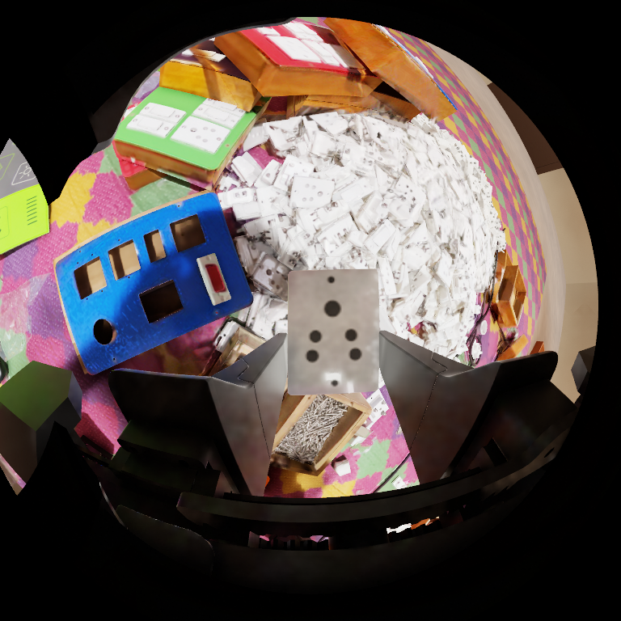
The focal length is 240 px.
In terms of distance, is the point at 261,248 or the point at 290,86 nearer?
the point at 290,86

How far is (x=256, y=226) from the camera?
0.291 m

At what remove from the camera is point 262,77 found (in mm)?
165

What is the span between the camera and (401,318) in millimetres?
388

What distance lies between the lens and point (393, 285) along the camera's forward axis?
0.359m

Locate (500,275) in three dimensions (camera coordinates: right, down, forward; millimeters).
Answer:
(601, -111, 583)

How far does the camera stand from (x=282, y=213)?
327 millimetres

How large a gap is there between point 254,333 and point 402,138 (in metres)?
0.431

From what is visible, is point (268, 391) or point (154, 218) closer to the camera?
point (268, 391)

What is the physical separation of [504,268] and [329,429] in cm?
71.1

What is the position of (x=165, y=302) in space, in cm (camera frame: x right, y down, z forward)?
(-18.9, -1.1, 27.3)

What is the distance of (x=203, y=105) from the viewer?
0.199 m

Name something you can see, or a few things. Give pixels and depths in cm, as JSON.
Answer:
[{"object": "box", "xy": [398, 70], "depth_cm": 17.4}, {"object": "socket", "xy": [338, 305], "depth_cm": 10.8}, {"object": "green board", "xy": [175, 117], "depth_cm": 18.4}]

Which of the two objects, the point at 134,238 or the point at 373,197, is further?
the point at 373,197

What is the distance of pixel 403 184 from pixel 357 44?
24.1cm

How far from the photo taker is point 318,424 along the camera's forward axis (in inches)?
12.58

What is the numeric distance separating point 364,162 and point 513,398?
0.356m

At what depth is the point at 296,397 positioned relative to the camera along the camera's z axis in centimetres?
29.0
